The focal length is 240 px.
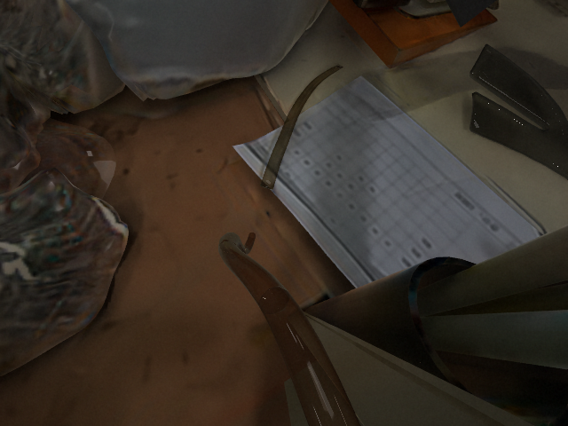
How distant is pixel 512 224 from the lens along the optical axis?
0.225 metres

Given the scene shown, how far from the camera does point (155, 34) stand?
0.670 ft

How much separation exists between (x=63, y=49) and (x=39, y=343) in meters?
0.240

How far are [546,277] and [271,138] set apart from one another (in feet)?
0.729

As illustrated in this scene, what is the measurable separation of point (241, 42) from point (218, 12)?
0.029 m

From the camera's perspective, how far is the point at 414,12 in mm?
292

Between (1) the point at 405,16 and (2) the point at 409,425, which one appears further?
(1) the point at 405,16

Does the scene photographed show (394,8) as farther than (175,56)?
Yes

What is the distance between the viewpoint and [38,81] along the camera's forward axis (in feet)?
0.712

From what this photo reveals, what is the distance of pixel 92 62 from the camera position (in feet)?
0.731

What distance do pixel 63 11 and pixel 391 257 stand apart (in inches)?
13.54

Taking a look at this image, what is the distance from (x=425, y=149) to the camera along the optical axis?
0.817 feet

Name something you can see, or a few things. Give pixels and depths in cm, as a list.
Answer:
- translucent strip [272, 177]: 20.8 cm
- brown hose [314, 390]: 2.8 cm

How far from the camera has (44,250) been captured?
6.94 inches

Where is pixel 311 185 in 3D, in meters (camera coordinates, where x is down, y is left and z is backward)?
(-0.025, -0.025, -0.225)

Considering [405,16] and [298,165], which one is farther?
[405,16]

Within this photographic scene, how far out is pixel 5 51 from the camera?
0.190 metres

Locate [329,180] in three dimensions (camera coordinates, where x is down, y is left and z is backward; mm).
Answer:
(-31, -43, -230)
